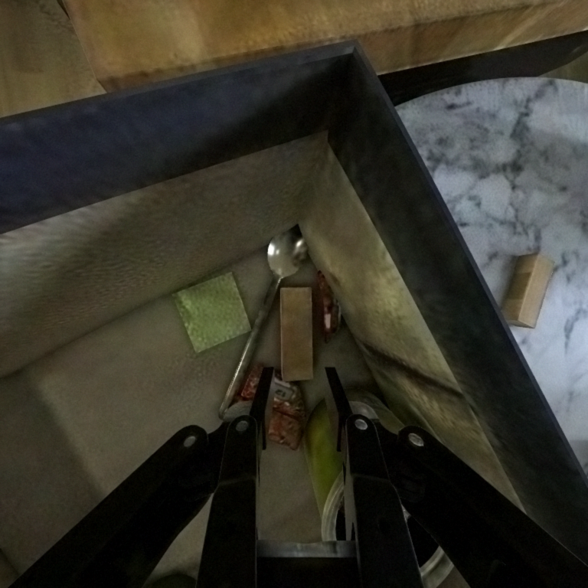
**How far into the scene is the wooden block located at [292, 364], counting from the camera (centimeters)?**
13.9 cm

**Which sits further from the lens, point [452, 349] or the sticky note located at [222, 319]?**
the sticky note located at [222, 319]

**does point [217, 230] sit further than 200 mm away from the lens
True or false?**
false

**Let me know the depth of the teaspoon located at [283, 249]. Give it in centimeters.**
15.1 cm

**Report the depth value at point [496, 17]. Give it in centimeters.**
13.1 cm

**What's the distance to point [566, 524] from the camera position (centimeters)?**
5.9 cm

